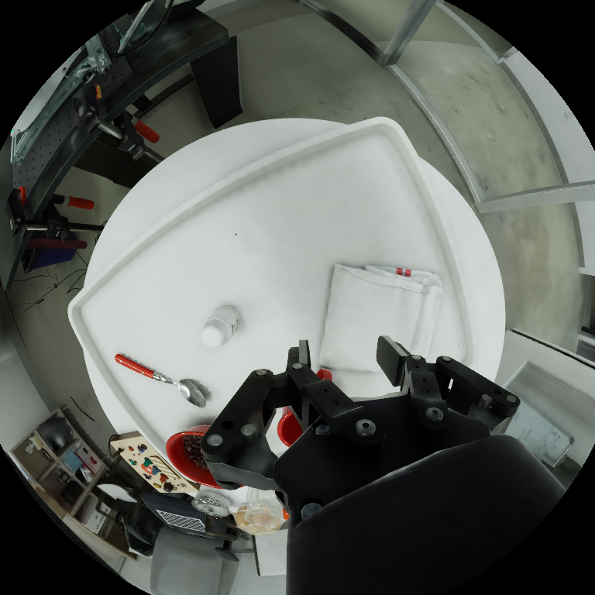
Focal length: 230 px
**Question:** does the white folded towel seen at x=355, y=290 sit further than 590 millimetres away from the lens
**Answer:** No.

**Question:** does pixel x=183, y=80 sit further than 2000 millimetres away from the lens
**Answer:** No.

**Question:** does the spoon seen at x=184, y=390 sit further than 100 millimetres away from the lens
**Answer:** Yes.

**Question:** does the red bowl seen at x=172, y=447 sit further than 600 millimetres away from the lens
**Answer:** No.

**Question:** does the small steel pot seen at x=207, y=493 sit further than 200 millimetres away from the lens
**Answer:** Yes.

**Question:** does the white bottle seen at x=219, y=322 sit further than 400 millimetres away from the lens
**Answer:** No.

**Question:** More than 160 millimetres between the camera and the wooden busy board seen at x=146, y=464?
**Answer:** Yes.

